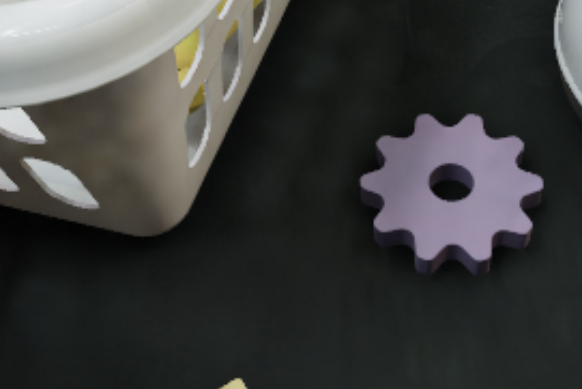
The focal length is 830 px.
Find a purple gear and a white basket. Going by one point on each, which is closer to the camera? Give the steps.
Purple gear: pixel (471, 239), depth ≈ 23.4 cm
White basket: pixel (99, 110), depth ≈ 18.6 cm
Comparison: 18.6 < 23.4
Closer: white basket
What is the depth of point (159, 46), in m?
0.158
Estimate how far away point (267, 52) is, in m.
0.299
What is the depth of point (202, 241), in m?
0.249
